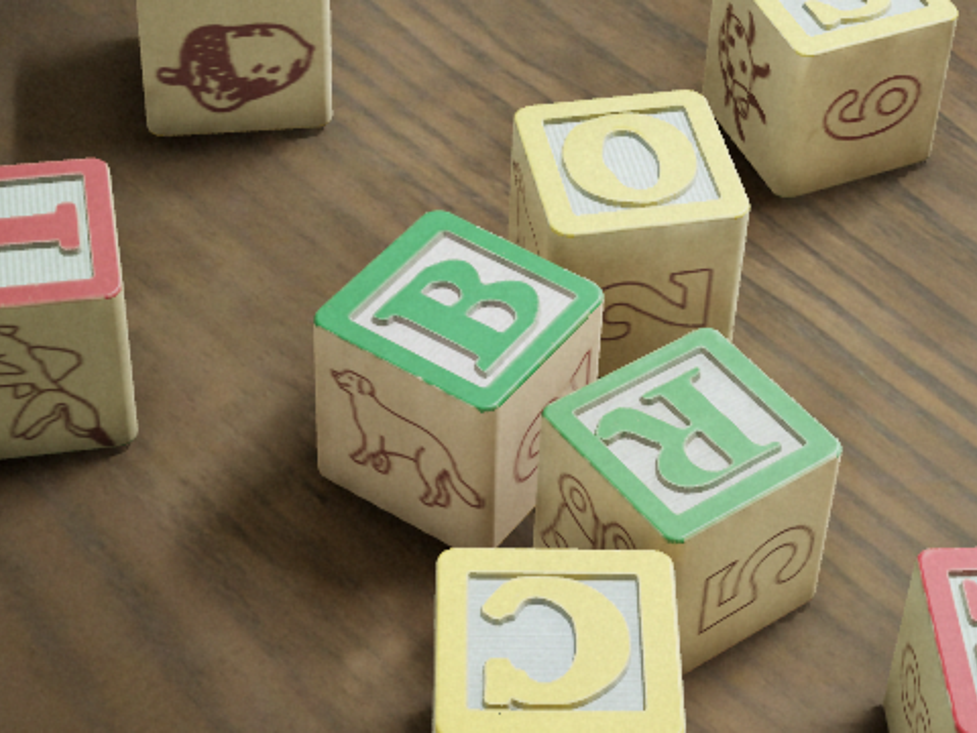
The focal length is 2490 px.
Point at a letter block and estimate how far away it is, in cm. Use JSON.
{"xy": [420, 381], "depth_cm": 33.1}
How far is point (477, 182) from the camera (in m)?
0.407
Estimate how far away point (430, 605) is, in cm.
34.3
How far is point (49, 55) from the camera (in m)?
0.423
